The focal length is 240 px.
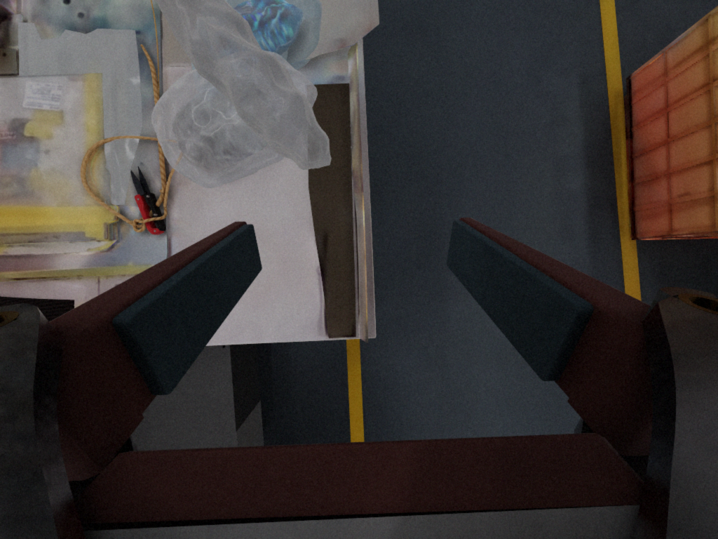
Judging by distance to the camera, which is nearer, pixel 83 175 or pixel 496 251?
pixel 496 251

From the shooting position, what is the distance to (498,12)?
121.3cm

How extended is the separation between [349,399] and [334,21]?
1237 millimetres

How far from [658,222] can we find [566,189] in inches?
14.07

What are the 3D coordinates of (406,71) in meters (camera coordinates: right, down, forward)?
(0.231, -0.966, 1.194)

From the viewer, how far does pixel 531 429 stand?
114.9cm

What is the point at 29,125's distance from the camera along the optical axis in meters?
0.342

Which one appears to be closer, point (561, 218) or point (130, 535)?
point (130, 535)

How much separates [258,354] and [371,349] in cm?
52.8

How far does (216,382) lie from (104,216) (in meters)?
0.595

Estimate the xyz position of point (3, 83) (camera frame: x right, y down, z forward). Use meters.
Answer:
(-0.498, -0.261, 0.343)

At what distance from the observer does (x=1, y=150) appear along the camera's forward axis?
13.38 inches

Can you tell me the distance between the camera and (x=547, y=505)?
0.061ft

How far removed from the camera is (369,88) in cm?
118.7

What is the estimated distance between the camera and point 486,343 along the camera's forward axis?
115.8 centimetres

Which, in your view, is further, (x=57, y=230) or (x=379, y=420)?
(x=379, y=420)

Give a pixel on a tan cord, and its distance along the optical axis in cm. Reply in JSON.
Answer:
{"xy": [164, 184], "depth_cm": 34.6}

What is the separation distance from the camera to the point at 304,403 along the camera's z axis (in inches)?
44.56
